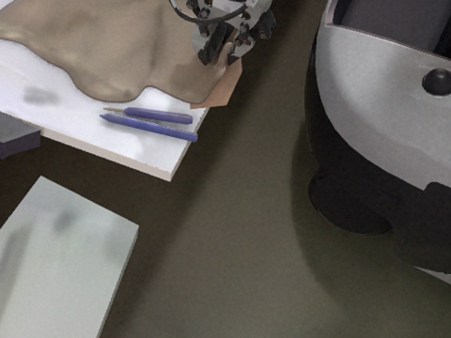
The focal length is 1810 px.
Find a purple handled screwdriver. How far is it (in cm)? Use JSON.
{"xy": [157, 115], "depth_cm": 189.9}
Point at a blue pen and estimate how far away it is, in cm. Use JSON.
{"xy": [146, 127], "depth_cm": 188.9}
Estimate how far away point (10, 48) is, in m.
1.947
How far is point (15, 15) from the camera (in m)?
1.968
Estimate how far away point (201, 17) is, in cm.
188.2
